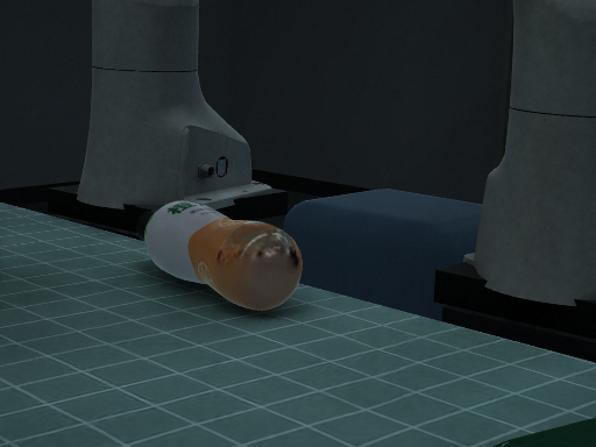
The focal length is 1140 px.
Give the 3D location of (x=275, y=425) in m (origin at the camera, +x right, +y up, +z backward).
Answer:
(-0.013, -0.113, -0.636)

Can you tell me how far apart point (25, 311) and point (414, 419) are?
13.08 inches

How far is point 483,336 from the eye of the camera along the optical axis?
2.715 ft

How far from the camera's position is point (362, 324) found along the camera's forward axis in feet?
2.780

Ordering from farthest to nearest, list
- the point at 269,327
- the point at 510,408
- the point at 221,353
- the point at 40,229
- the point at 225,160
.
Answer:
the point at 225,160
the point at 40,229
the point at 269,327
the point at 221,353
the point at 510,408

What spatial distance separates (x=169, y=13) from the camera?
3.763ft

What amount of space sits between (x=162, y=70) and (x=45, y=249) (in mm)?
228

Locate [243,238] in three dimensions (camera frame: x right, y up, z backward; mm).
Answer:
(-40, -11, -846)

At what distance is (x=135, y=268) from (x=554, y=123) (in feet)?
1.246

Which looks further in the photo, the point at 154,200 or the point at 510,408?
the point at 154,200

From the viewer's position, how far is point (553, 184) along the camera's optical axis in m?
0.853

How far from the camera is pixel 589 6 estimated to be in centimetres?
82.7

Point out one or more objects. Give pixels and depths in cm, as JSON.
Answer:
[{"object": "orange drink bottle", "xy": [235, 265], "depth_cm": 83.9}]

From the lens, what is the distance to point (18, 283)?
92.4 centimetres

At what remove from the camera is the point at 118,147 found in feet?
3.818

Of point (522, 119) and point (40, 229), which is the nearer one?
point (522, 119)

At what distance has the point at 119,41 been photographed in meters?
1.147

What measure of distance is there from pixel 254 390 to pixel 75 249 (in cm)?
41.3
